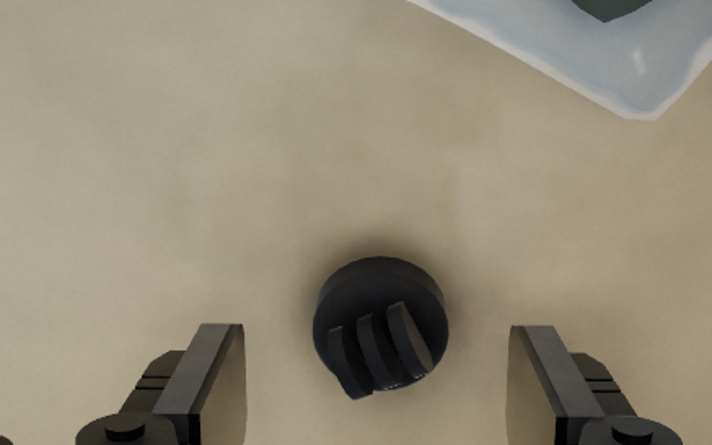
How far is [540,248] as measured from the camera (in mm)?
174

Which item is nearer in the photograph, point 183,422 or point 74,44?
point 183,422

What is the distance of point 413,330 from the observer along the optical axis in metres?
0.166

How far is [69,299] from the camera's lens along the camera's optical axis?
0.600ft

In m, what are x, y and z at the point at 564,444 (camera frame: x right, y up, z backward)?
(0.028, -0.030, -0.119)

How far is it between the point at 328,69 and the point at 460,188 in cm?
3.4

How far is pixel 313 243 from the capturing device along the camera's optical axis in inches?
6.91

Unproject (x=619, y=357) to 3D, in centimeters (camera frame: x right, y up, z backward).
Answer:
(5.5, -2.8, -18.5)

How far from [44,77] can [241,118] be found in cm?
3.6

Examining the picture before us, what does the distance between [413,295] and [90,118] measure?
2.70 inches

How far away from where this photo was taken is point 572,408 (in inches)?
4.73

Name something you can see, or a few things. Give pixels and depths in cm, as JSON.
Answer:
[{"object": "round black knob", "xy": [377, 300], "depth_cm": 16.8}]

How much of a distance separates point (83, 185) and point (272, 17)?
0.050 m

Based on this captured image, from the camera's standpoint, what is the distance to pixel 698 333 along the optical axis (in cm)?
18.2

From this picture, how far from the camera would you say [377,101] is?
0.533 ft

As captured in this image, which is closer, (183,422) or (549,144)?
(183,422)

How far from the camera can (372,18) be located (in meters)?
0.156

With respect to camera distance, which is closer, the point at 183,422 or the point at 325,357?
the point at 183,422
